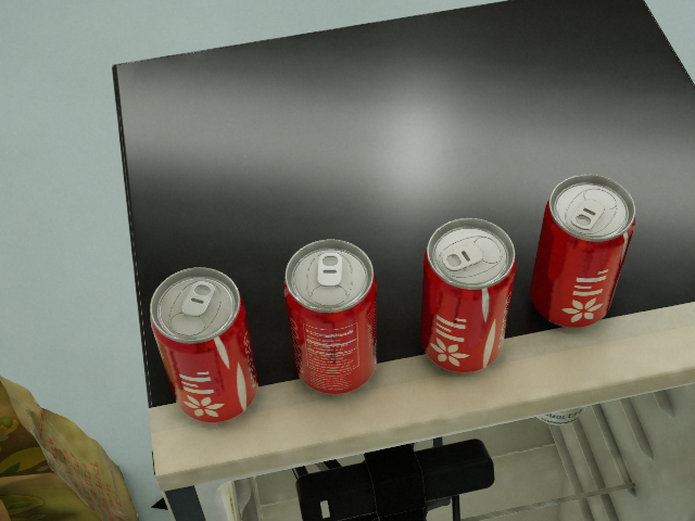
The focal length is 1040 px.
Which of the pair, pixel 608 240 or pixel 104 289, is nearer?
pixel 608 240

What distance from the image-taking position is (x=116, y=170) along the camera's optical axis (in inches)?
75.27

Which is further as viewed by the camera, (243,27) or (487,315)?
(243,27)

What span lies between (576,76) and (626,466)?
1.433 ft

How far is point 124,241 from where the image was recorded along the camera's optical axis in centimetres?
181.1

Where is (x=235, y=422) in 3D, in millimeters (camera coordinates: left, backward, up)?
(73, -675, -105)

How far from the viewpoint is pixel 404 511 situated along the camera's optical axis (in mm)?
868

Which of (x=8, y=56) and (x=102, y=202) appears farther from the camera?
(x=8, y=56)

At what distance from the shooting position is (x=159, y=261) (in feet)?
2.484

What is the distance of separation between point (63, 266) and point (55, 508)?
569 millimetres

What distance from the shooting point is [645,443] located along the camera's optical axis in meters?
1.000

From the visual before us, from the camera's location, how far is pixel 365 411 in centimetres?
67.7

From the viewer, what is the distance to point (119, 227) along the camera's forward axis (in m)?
1.830

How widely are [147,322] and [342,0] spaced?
1580 mm

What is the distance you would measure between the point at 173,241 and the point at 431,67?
26.9cm

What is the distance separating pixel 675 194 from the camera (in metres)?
0.781

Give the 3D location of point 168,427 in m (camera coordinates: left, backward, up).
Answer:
(0.116, -0.674, -0.108)

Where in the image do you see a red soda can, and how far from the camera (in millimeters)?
(569, 296), 677 millimeters
